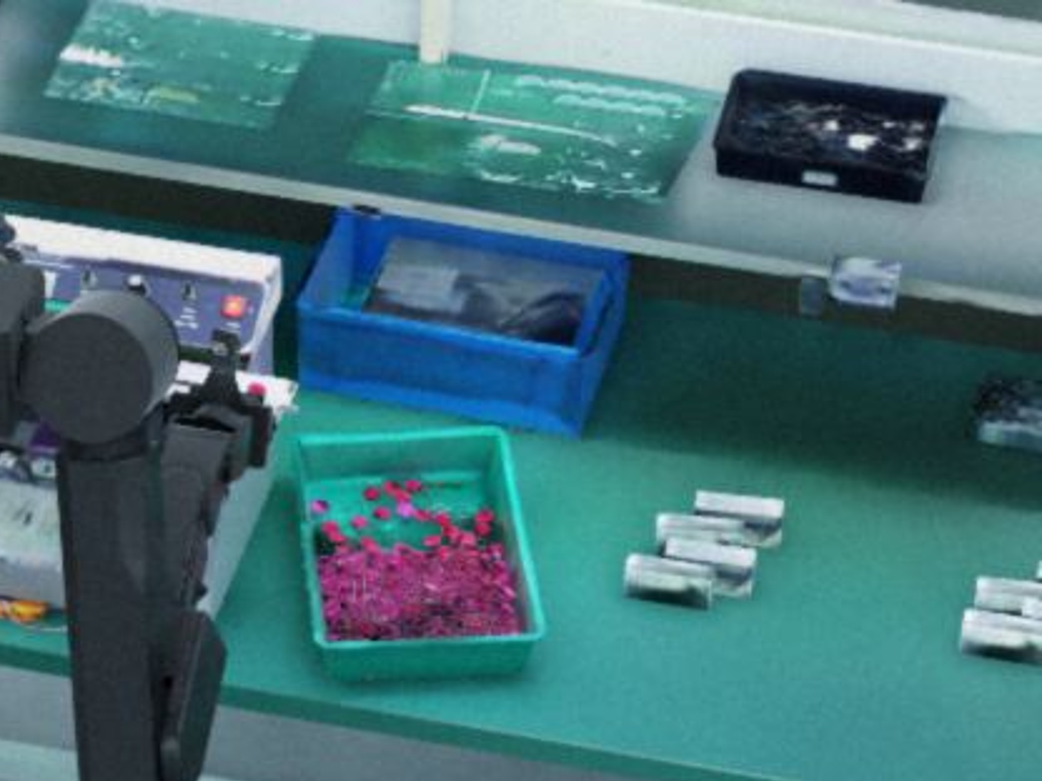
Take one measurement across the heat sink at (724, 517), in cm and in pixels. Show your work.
True size ≈ 9.4 cm
Edge pixels: (693, 514), (781, 524)
Apparent size = √((781 - 693)² + (524 - 514)²) = 89 px
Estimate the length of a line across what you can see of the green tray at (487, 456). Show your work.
True size ≈ 24.0 cm
Edge pixels: (305, 566), (526, 538)
Apparent size = √((526 - 305)² + (566 - 538)²) = 223 px
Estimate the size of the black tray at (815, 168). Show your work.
True size ≈ 24.5 cm
Edge pixels: (718, 119), (936, 150)
Apparent size = √((936 - 718)² + (150 - 119)²) = 220 px
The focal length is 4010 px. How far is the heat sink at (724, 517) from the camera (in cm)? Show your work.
Depth = focal length · true size / apparent size = 4010 · 9.4 / 89 = 423.5 cm
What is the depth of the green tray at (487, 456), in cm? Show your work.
Depth = focal length · true size / apparent size = 4010 · 24.0 / 223 = 431.6 cm
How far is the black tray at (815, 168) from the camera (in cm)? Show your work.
Depth = focal length · true size / apparent size = 4010 · 24.5 / 220 = 446.6 cm
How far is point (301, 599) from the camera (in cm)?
427.8
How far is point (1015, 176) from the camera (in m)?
4.372
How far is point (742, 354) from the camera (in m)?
4.631
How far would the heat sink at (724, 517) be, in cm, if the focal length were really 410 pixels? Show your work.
Depth = focal length · true size / apparent size = 410 · 9.4 / 89 = 43.3 cm
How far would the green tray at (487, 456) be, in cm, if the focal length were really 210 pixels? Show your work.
Depth = focal length · true size / apparent size = 210 · 24.0 / 223 = 22.6 cm
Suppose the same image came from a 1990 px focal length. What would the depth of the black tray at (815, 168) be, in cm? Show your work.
Depth = focal length · true size / apparent size = 1990 · 24.5 / 220 = 221.6 cm
